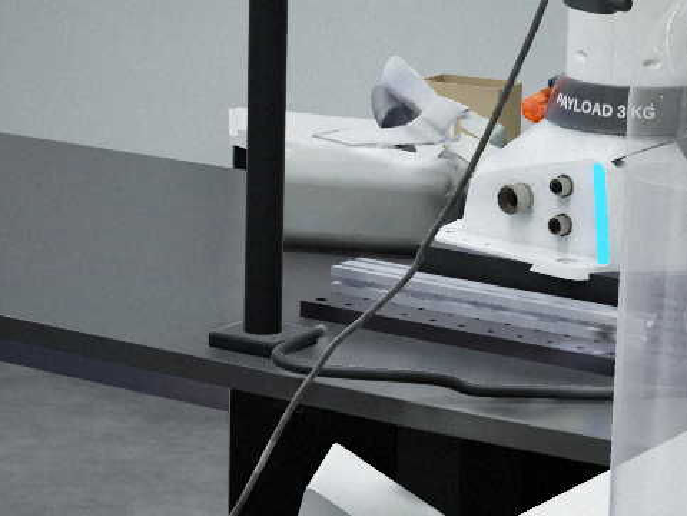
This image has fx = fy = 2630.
What's the camera depth reading for the point at column 461, row 489? No need to be exact. Say it as you would aloud.
two hundred twelve centimetres
Between the bottle at column 684, row 447 and the point at column 129, row 181, how far is it? No need to be exact. Say it as you would aloud.
one hundred forty-four centimetres
Is the bottle at column 684, row 447 or the point at column 261, row 46 the nearer one?
the bottle at column 684, row 447
What is the depth value of the point at column 178, row 240? No need to be exact. Say it as you would aloud.
two hundred twenty-six centimetres
I want to know how far the point at column 315, row 301 is from the camera. No need to be exact. Say it as you would aloud.
two hundred one centimetres
How much distance separates the camera from the point at column 394, row 217? No need to be exact. Say it as you would aloud.
two hundred twenty centimetres
Say how far the point at column 261, row 46 is from the point at column 570, row 331. No need to be exact. Say it as you would aloud.
thirty-one centimetres
Can you tell how far the point at column 570, row 331 is from the camera? No need to be exact. Say it as you would aloud.
one hundred ninety-three centimetres
